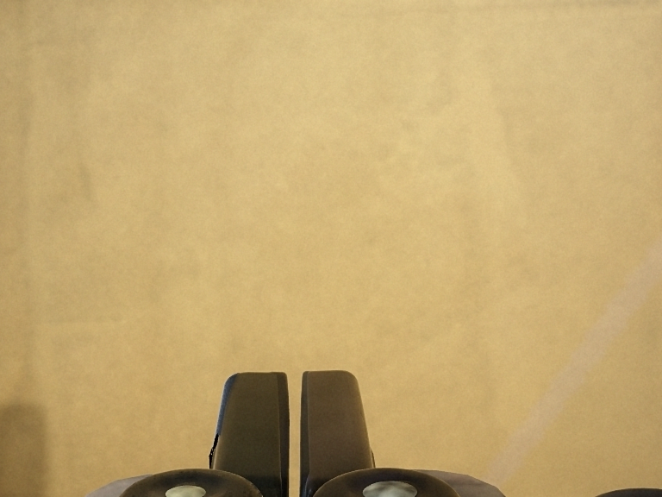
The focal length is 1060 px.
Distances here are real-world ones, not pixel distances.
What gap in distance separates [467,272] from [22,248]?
8.7cm

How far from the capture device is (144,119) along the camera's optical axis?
0.660 feet

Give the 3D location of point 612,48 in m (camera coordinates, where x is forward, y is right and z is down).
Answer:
(0.200, 0.053, -0.037)

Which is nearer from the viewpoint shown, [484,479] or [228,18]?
[228,18]

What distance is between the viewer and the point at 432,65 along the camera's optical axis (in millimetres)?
200

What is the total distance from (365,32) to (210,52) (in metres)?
0.03

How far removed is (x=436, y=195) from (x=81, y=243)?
0.07 meters

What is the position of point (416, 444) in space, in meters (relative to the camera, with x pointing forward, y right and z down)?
(0.217, 0.017, 0.040)

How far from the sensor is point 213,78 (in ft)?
0.66

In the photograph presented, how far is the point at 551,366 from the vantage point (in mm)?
214

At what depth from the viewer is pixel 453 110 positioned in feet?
0.66

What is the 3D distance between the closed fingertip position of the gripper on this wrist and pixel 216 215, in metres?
0.08

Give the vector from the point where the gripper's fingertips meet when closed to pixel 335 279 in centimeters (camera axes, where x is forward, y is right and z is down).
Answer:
(8.0, 0.5, -1.8)

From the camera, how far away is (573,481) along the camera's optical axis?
0.720ft

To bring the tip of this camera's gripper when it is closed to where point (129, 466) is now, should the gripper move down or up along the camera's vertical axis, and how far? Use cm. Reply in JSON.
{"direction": "down", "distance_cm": 2.0}

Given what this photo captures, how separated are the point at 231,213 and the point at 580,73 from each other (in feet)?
0.23

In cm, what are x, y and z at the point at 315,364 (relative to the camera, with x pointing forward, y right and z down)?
(21.3, -0.3, 2.3)

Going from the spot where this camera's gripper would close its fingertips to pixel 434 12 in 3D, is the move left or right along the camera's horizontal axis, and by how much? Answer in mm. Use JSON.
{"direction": "right", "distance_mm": 23}

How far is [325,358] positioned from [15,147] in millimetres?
73

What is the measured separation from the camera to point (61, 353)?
211mm

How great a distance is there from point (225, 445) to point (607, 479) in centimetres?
13.9

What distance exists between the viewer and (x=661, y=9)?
199 mm

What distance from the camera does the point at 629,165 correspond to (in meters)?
0.20

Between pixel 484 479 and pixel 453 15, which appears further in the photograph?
pixel 484 479
